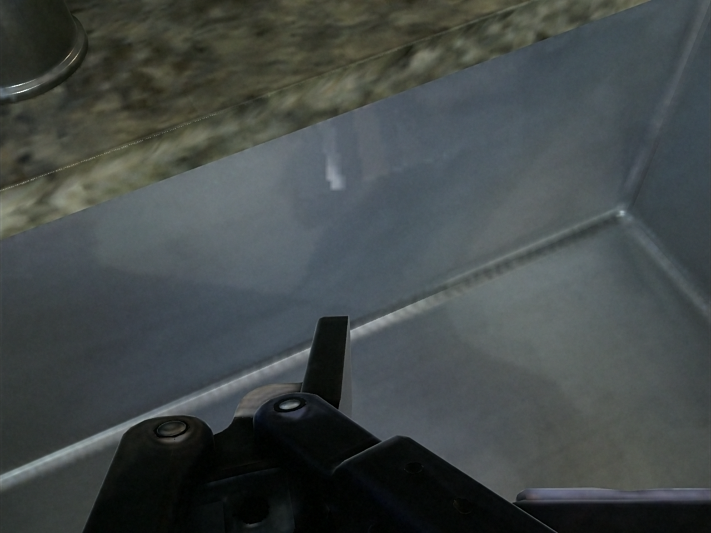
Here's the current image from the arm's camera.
the point at <484, 3> z-depth - 23.4 centimeters.
depth offset the point at <574, 400> relative to the point at <277, 462> - 22.1 centimeters.
3D dist the point at <574, 400> to the point at <277, 462> - 25.3 centimeters.
